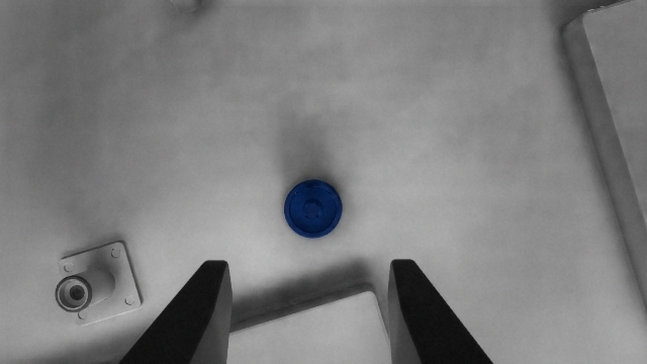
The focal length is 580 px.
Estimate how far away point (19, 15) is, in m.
0.15
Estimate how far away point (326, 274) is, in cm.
14.7
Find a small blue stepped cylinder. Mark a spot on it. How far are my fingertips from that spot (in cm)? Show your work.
Where the fingertips would meet: at (309, 278), depth ≈ 10.9 cm
Small blue stepped cylinder: at (322, 203), depth ≈ 13.4 cm
Forward = object depth - fingertip depth = 13.4 - 10.9 = 2.5 cm
Right of the fingertips ≈ 0.2 cm
Down from the fingertips ≈ -1.3 cm
Distance = √(forward² + right² + down²) = √(2.5² + 0.2² + (-1.3)²) = 2.8 cm
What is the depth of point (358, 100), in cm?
14.8
